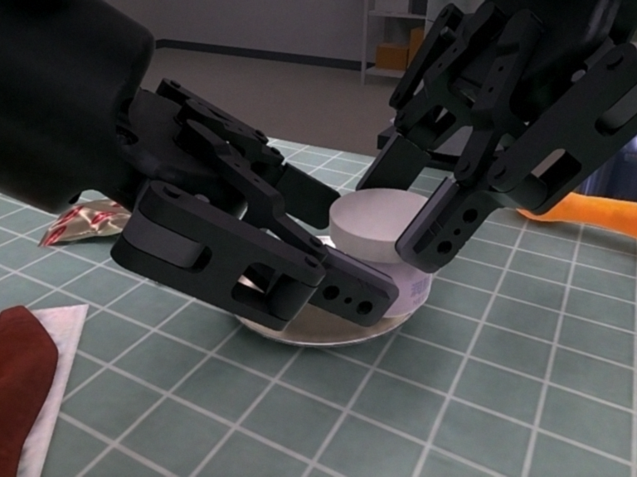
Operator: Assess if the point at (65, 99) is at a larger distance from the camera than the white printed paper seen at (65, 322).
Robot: nope
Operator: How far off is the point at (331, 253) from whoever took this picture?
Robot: 18.8 centimetres
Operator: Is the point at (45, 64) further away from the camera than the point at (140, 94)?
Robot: nope
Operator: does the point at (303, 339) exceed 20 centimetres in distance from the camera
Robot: yep
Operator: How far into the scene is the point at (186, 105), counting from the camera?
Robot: 20.6 centimetres
